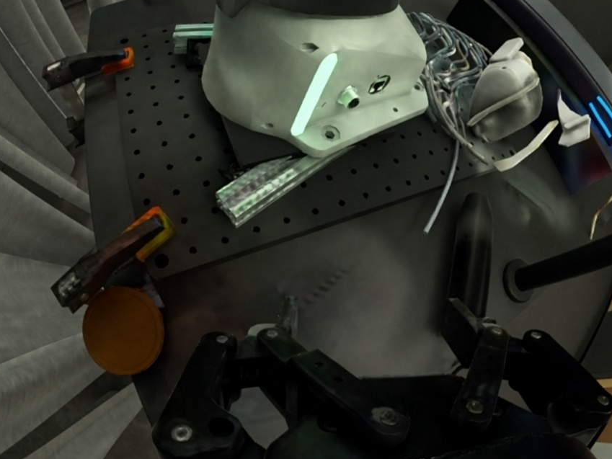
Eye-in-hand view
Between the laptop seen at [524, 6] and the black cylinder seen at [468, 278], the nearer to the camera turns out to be the black cylinder.
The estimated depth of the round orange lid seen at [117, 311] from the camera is 7.9 inches.
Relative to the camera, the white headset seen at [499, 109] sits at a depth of 12.3 inches.
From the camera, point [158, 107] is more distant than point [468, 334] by 5.4 inches.
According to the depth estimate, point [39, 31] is 27.0 inches from the camera.
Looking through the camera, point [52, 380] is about 13.4 inches away.
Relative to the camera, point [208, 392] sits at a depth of 3.1 inches.
